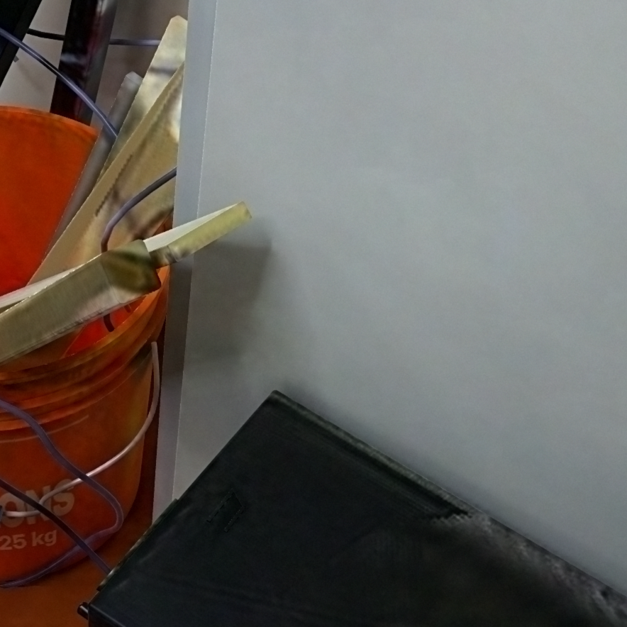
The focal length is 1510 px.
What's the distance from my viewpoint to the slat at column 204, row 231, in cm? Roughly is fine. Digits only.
91
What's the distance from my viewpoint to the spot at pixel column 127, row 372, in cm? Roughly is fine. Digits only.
125
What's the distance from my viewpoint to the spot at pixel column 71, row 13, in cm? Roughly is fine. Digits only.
127
